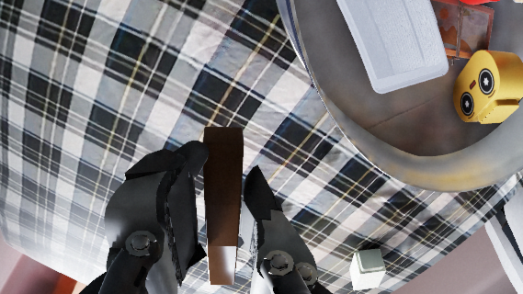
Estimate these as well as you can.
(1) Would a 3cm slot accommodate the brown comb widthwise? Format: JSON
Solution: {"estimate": true}
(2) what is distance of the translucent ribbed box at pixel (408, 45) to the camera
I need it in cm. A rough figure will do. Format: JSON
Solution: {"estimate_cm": 13}
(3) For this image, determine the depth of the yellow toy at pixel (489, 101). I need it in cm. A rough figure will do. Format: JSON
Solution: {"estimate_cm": 13}
